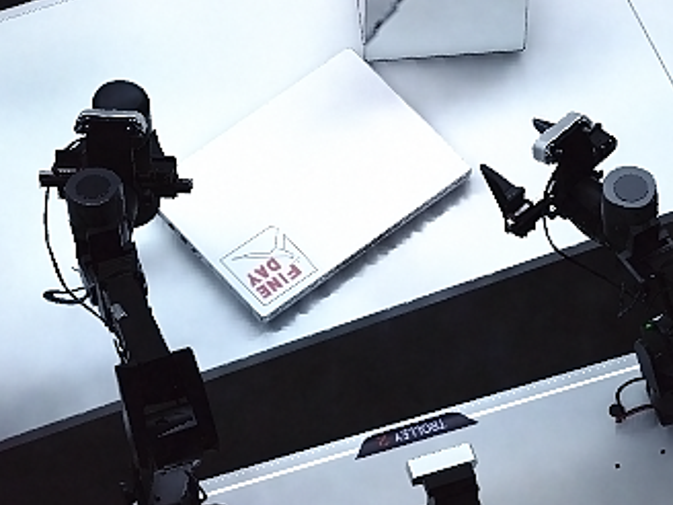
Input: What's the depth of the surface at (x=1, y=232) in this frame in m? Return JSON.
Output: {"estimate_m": 4.48}
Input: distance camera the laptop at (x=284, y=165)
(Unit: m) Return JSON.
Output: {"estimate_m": 4.50}
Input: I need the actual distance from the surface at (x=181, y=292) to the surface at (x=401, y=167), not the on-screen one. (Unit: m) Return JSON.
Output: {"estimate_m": 0.30}
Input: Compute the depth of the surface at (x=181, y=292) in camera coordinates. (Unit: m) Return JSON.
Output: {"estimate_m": 4.44}
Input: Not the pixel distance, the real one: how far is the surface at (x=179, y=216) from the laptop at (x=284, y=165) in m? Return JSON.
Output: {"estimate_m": 0.14}
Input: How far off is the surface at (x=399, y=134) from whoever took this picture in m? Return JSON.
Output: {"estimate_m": 4.53}
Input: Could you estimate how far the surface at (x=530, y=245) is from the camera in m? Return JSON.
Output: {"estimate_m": 4.48}
